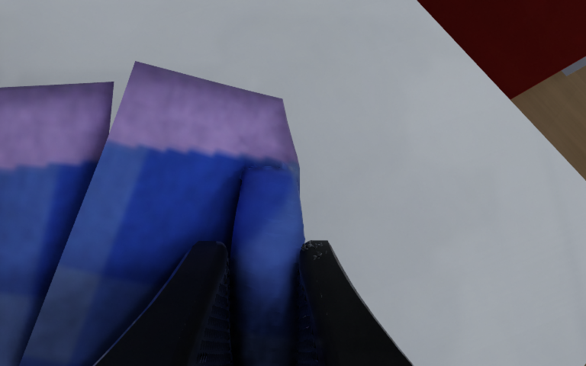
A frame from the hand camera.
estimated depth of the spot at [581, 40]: 94.7 cm.
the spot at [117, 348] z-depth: 7.0 cm.
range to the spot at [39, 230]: 9.7 cm.
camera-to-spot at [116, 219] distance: 9.5 cm.
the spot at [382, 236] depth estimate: 25.7 cm.
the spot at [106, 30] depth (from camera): 23.9 cm.
